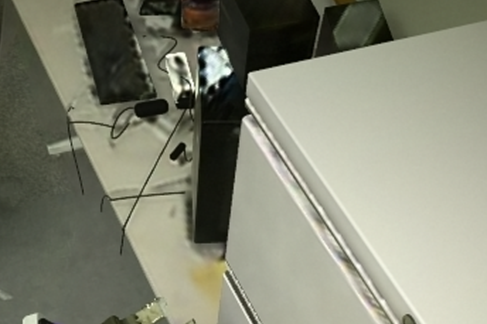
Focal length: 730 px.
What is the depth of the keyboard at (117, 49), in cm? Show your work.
True size ≈ 14.6 cm
Edge pixels: (87, 58), (138, 44)
Size in pixels = √((138 − 87)² + (58 − 44)²) = 53 px
Depth = focal length × true size ÷ size in pixels = 730 × 14.6 ÷ 53 = 201.1 cm
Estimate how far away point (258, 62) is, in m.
1.399
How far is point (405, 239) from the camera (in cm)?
66.9
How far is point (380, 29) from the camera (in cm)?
159.3
